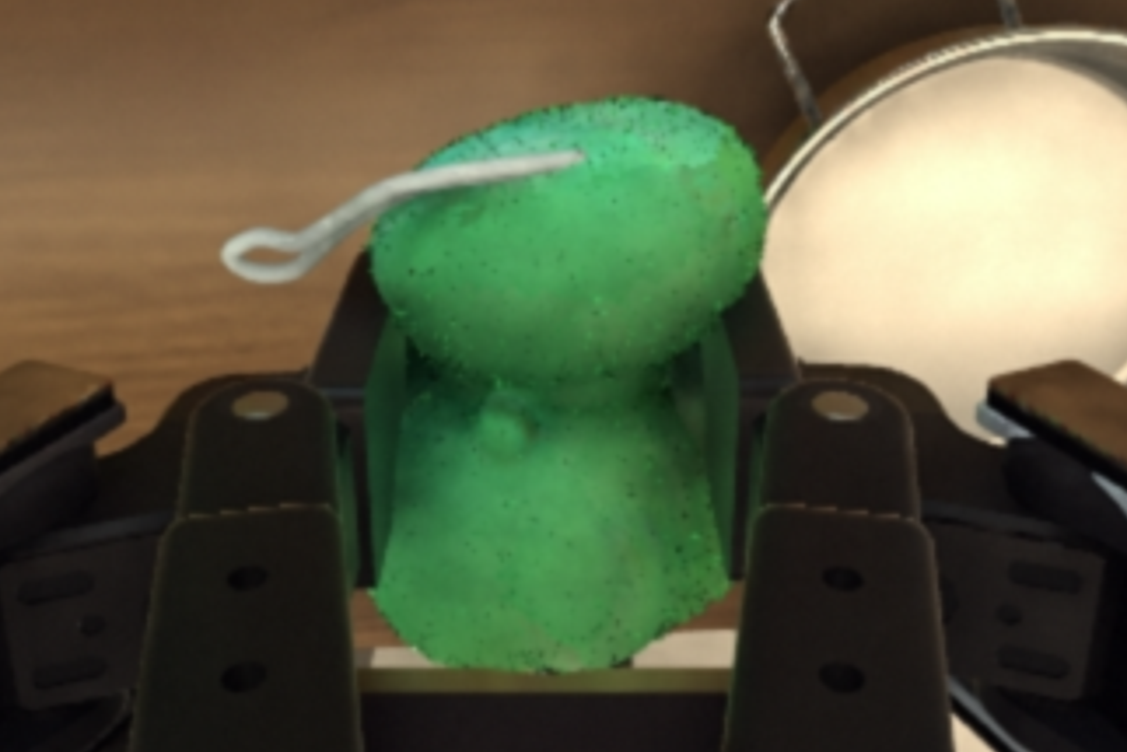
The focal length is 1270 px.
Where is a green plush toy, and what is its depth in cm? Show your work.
Pixel: (558, 568)
Opposite edges: (459, 140), (672, 625)
Size in pixels = √((672 − 459)² + (625 − 140)²) = 530 px
Actual size ≈ 5.6 cm
Depth = focal length × actual size / size in pixels = 1270 × 5.6 / 530 = 13.4 cm
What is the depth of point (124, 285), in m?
0.235
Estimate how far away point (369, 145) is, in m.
0.225
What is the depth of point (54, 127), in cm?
22.4
